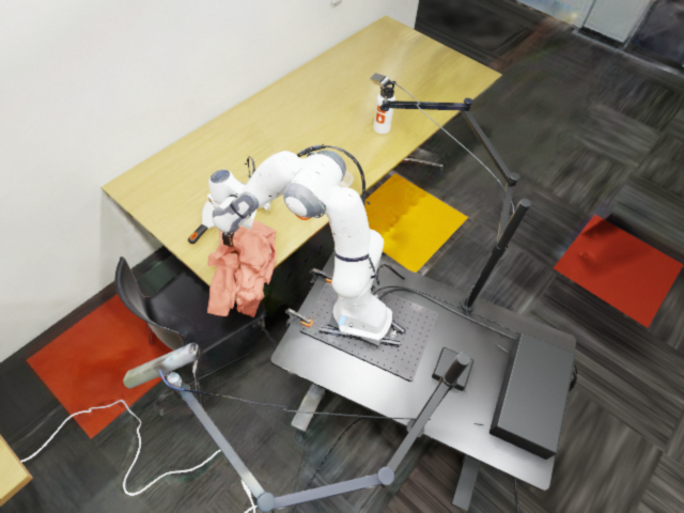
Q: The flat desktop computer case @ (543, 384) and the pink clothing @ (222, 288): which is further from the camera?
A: The pink clothing.
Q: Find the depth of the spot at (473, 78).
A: 2.83 meters.
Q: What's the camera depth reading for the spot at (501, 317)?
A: 1.87 meters.
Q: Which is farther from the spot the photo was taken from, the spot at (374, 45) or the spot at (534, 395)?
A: The spot at (374, 45).
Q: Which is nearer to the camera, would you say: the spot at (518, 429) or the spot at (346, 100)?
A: The spot at (518, 429).
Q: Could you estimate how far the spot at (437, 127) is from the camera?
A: 2.57 meters.
